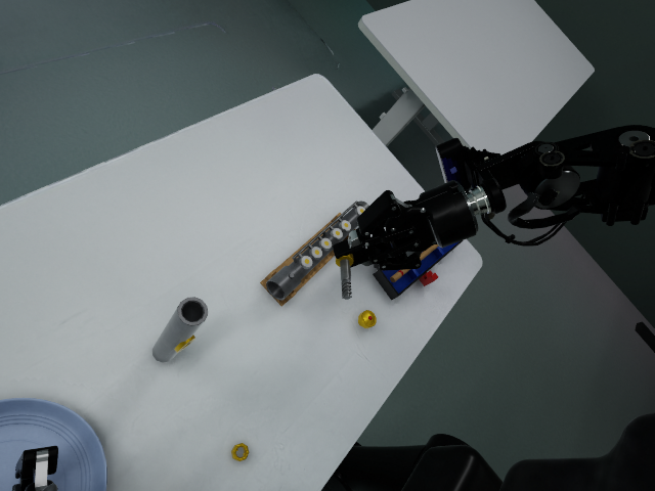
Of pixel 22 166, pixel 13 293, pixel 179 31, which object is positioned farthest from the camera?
pixel 179 31

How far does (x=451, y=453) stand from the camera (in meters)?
0.718

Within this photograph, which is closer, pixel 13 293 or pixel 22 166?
pixel 13 293

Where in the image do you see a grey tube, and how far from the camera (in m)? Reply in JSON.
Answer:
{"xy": [197, 309], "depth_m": 0.488}

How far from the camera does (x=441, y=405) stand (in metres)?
1.750

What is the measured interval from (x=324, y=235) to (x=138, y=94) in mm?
1324

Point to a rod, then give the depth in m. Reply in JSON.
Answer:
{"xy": [346, 292], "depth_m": 0.529}

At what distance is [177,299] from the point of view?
650mm

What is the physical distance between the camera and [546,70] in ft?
5.484

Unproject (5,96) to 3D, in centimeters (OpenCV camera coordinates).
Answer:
(-108.0, -50.0, 145.8)

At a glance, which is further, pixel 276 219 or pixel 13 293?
pixel 276 219

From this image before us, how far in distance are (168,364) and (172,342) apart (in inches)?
4.44

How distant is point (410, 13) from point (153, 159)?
3.347 feet

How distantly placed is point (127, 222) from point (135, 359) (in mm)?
209

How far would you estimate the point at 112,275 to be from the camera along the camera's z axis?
621 millimetres

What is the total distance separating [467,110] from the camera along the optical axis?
1270 mm

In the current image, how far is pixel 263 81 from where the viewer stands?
2.059 metres

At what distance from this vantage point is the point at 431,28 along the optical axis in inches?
54.43

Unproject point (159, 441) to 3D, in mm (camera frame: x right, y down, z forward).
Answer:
(-218, 253, 562)
